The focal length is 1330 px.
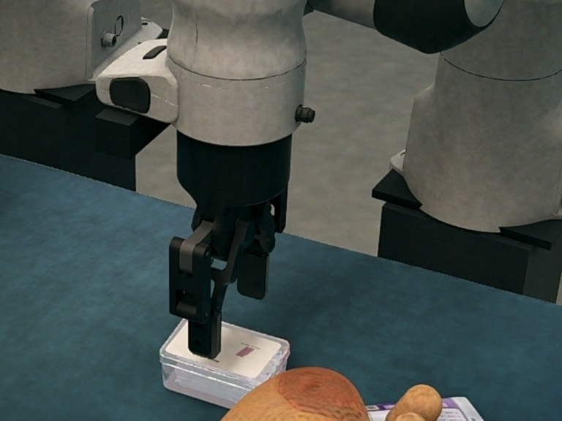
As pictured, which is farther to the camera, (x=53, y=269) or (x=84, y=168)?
(x=84, y=168)

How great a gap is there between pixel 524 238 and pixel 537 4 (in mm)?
208

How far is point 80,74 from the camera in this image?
136.7 cm

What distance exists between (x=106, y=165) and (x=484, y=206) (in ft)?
1.564

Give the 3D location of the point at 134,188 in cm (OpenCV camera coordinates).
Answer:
(-16.9, -2.5, 152.9)

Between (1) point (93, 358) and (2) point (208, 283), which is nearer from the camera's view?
(2) point (208, 283)

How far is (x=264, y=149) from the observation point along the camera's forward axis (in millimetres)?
834

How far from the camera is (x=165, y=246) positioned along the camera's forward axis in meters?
1.127

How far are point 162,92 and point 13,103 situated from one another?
577 millimetres

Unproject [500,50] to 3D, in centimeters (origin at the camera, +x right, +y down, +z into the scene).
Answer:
(18.0, -13.2, 109.5)

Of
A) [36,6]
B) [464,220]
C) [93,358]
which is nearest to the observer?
[93,358]

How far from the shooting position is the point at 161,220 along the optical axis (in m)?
1.162

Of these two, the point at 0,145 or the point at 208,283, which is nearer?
the point at 208,283

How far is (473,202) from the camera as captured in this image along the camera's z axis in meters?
1.161

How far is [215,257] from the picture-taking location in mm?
888

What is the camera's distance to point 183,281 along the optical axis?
2.791 feet

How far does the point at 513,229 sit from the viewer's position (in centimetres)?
116.3

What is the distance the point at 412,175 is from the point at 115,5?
39.8 cm

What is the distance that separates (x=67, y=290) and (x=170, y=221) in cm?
13.4

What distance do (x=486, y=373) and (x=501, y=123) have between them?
23.9 cm

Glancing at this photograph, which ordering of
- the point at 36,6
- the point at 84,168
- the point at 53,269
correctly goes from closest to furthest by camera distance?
the point at 53,269 → the point at 36,6 → the point at 84,168

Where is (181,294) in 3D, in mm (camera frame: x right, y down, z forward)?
(-65, 55, 868)

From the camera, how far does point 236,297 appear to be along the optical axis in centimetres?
106.8
